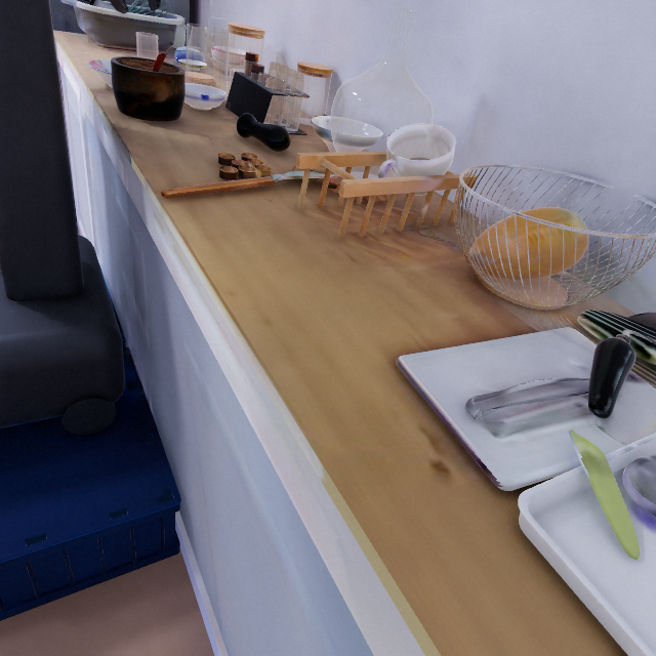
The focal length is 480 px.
What distance separates the green utensil at column 622, row 523 from the camera?
A: 0.330 m B: 0.153 m
A

I'd like the distance from the camera to the wooden dish rack at column 412, row 183.
A: 1.214 m B: 0.673 m
B

How do the black pestle at column 279, row 140 and pixel column 432, row 598 compare, which is closer to the camera?
A: pixel column 432, row 598 B: the black pestle at column 279, row 140
A

From this vantage point, how far off is pixel column 51, row 205?
A: 0.869 m B: 1.709 m
A

What's the depth to the wire fruit basket at column 534, row 289?
A: 1.382 m B: 0.630 m
B

